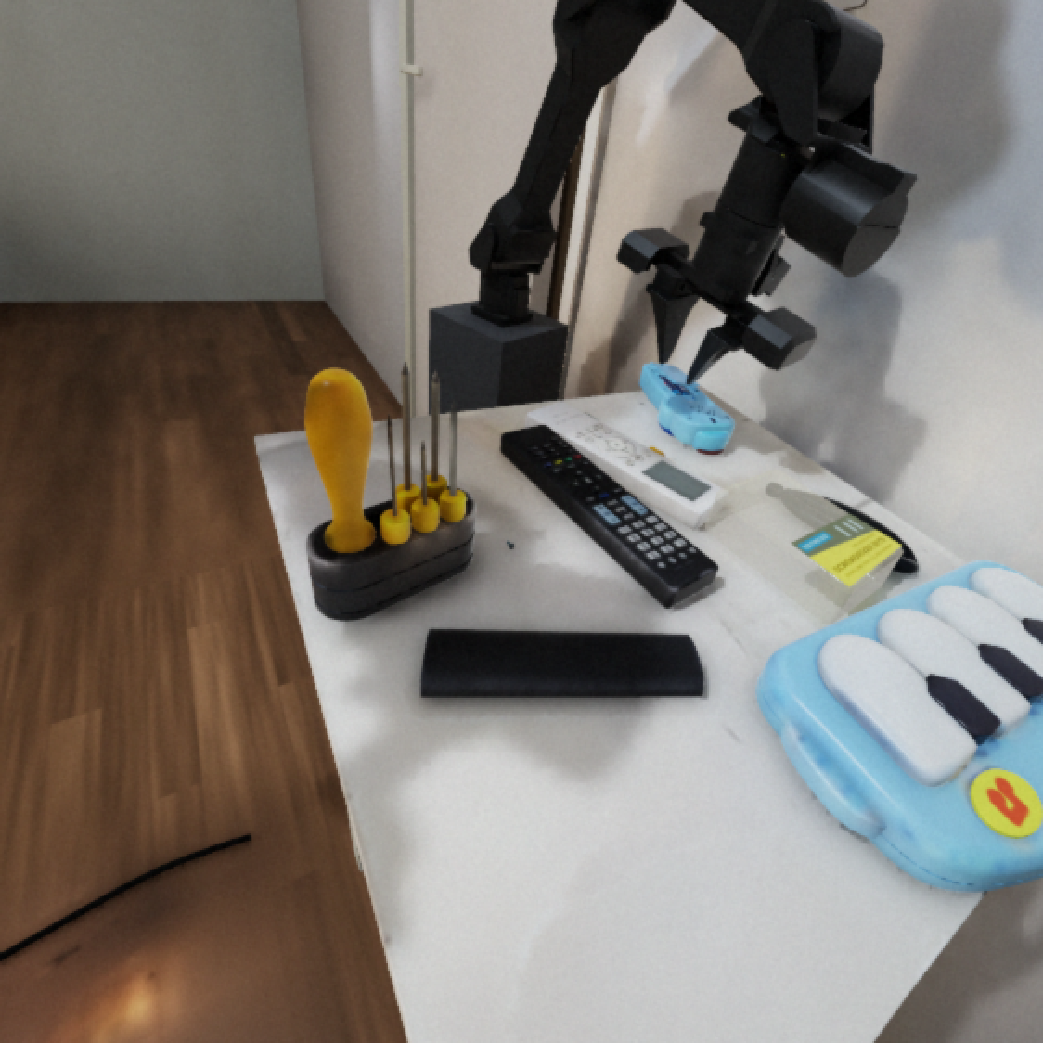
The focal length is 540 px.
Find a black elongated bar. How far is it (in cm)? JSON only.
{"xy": [583, 669], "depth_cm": 29.2}
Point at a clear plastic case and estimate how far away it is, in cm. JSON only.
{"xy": [774, 529], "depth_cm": 38.8}
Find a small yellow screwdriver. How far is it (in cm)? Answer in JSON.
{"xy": [409, 496], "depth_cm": 31.4}
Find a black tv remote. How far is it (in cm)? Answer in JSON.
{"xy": [656, 542], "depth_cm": 37.8}
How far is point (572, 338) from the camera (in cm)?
100.2
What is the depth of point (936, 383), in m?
0.517
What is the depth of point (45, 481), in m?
1.368
